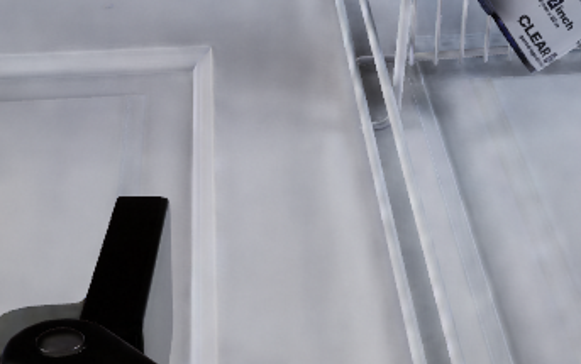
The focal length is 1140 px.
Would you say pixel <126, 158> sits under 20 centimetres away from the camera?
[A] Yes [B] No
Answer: B
